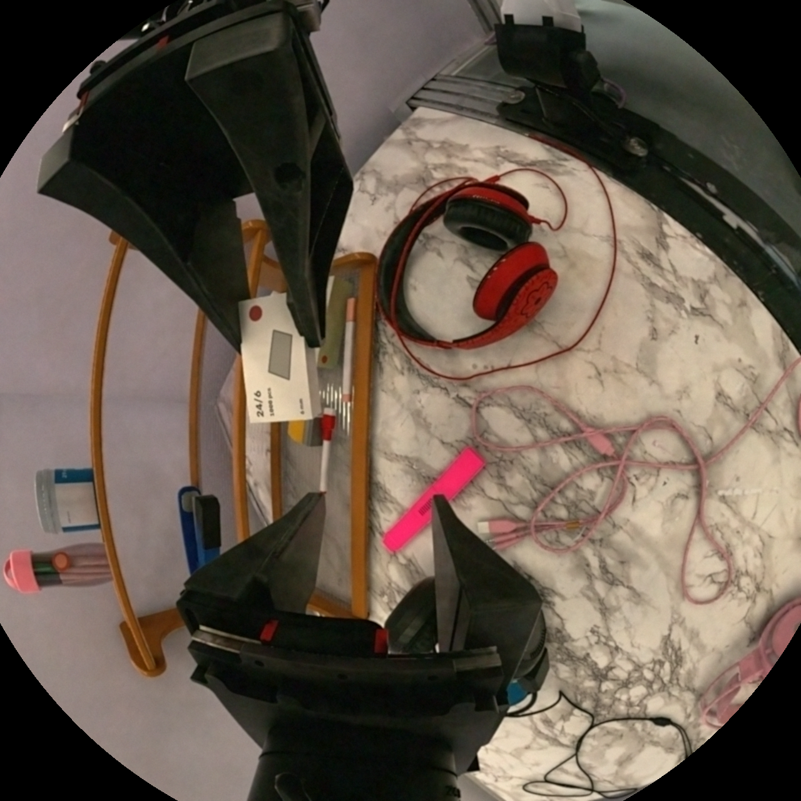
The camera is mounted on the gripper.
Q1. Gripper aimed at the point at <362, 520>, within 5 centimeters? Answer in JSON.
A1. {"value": false}

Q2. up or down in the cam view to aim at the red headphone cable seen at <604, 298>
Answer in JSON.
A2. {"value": "up"}

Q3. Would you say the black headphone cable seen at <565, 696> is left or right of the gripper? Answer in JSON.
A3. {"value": "right"}

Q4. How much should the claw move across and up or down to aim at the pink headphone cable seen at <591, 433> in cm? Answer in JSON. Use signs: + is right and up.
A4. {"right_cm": 18.2, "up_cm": 1.4}

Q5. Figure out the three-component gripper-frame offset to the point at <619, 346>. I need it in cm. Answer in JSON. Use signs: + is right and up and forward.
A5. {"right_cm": 21.5, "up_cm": 9.3, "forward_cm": 10.8}

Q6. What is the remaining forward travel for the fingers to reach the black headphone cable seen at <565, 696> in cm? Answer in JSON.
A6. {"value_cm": 3.1}

